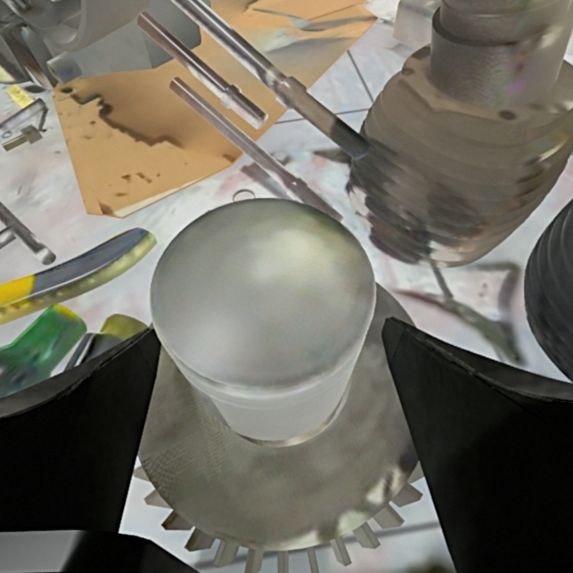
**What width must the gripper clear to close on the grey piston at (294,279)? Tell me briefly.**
56mm or so.

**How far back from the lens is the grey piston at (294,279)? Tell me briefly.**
It's about 97mm away.

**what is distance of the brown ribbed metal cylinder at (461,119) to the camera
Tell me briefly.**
It's roughly 204mm from the lens.

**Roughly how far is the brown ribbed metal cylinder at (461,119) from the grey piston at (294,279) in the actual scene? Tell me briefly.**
Roughly 163mm in a straight line.

